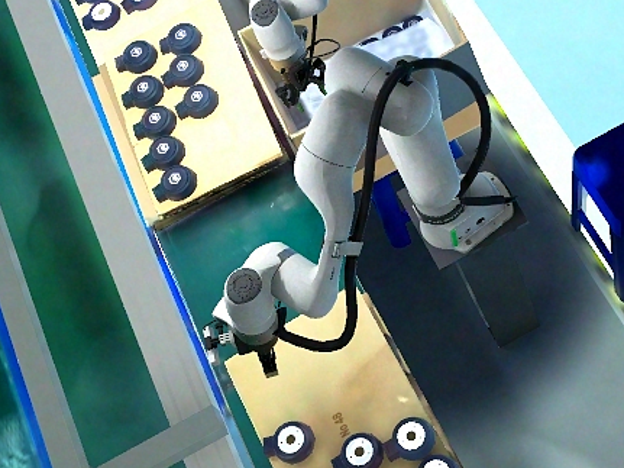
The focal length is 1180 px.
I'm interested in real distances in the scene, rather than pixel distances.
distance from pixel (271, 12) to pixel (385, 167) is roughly 0.67 m
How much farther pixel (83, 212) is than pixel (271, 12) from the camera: 0.41 m.
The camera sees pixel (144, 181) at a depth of 3.07 m.
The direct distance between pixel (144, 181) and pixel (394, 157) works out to 0.84 m.
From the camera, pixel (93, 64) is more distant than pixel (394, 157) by 0.86 m.
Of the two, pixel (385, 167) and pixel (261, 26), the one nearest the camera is pixel (261, 26).
